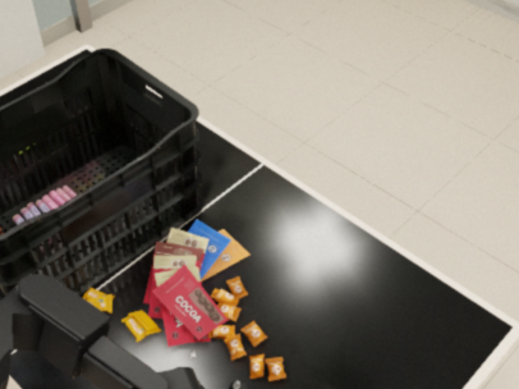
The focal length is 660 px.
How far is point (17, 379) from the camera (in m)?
1.44
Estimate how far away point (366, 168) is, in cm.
295.3
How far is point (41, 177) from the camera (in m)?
1.75
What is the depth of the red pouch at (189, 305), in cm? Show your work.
True size ≈ 15.4 cm
Endpoints: (168, 278), (210, 331)
Size in the image = √((210 - 168)² + (331 - 278)²) = 68 px
Distance = focal length × true size / size in the image = 660 × 15.4 / 68 = 149.5 cm
